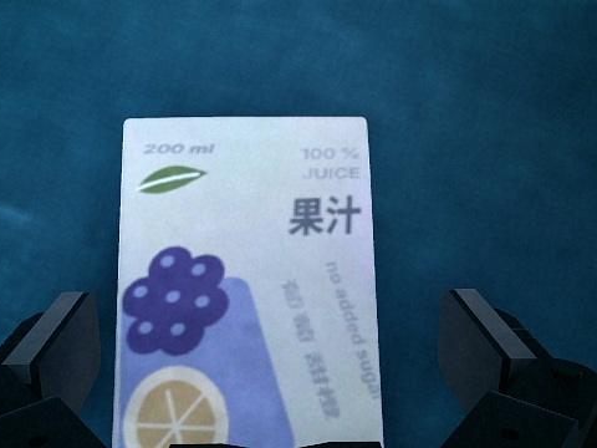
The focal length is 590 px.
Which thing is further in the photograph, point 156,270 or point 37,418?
point 156,270

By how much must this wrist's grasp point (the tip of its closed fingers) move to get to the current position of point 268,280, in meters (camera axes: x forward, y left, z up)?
(-0.012, 0.000, 0.010)

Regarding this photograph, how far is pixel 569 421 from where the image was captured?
82 mm

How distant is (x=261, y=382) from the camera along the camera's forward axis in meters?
0.14

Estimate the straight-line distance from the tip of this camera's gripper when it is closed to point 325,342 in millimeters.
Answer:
20

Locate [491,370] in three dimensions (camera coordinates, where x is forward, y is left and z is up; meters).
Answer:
(0.115, -0.037, -0.028)

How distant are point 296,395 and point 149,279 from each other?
0.04 m

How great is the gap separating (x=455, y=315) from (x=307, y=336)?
0.03 metres

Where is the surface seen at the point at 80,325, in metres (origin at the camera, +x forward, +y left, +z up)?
(0.129, 0.049, -0.023)

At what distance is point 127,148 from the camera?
0.14m

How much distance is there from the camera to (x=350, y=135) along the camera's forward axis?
5.88 inches

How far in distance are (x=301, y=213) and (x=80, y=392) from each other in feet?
0.21

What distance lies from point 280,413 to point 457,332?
0.04 m

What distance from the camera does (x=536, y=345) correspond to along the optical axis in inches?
4.88

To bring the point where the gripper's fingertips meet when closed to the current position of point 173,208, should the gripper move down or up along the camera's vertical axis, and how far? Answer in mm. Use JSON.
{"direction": "up", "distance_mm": 28}

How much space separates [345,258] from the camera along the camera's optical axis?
0.14 m

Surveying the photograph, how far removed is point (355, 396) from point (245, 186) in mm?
56

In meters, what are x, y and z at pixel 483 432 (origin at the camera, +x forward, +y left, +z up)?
(0.079, -0.024, -0.028)

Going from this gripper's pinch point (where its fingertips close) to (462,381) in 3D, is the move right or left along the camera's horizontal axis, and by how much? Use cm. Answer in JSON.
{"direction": "right", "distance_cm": 4.4}

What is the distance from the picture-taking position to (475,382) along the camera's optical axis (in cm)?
12.4

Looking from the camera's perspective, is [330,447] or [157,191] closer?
[330,447]

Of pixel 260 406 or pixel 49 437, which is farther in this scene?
pixel 260 406

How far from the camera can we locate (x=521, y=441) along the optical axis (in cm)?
7.7

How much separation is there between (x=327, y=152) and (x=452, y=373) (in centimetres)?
6.1

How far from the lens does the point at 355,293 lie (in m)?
0.14
